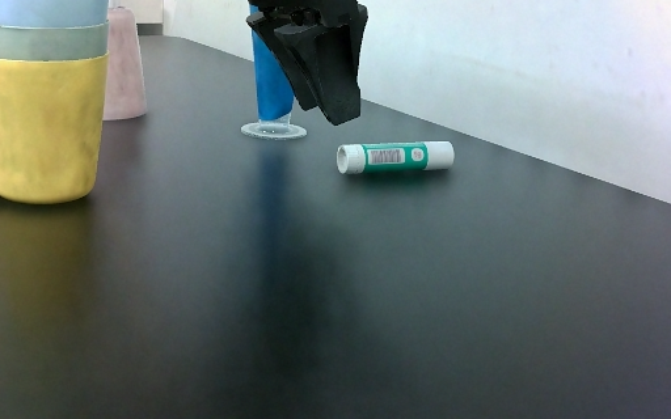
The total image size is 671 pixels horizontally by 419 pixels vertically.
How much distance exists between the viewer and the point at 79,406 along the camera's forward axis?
0.316 metres

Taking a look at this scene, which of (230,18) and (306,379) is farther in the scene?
(230,18)

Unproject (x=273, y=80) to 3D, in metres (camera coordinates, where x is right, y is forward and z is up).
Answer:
(-0.047, 0.690, 0.097)

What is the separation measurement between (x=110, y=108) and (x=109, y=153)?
10.2 cm

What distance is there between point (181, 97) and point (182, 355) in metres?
0.495

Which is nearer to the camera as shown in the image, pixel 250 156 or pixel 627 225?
pixel 627 225

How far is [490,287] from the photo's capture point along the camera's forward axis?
44.3 centimetres

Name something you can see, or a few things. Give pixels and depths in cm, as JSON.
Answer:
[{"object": "green cup", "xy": [20, 41], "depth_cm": 47.2}]

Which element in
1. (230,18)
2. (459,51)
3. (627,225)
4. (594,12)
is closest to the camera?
(627,225)

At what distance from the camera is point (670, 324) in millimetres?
415

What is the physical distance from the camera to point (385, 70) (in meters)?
0.839

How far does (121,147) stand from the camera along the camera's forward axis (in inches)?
25.37

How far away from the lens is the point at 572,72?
0.659 m

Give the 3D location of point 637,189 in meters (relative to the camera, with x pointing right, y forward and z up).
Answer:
(0.206, 0.624, 0.014)

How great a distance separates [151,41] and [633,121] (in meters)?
0.680

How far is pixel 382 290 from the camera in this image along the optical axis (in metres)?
0.431

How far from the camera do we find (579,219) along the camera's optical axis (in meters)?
0.554

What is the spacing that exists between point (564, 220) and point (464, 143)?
0.185m
